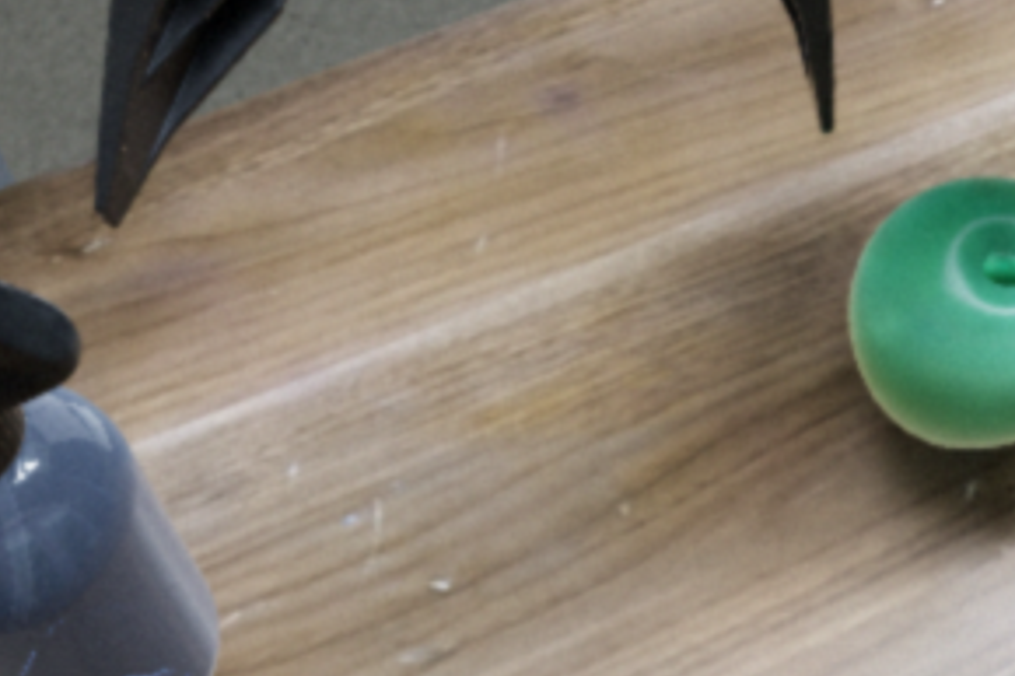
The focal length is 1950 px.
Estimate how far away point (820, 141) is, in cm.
60.3
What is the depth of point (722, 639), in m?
0.506
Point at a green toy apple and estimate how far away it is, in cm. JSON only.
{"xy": [974, 271], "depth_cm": 48.3}
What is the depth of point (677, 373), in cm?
55.5
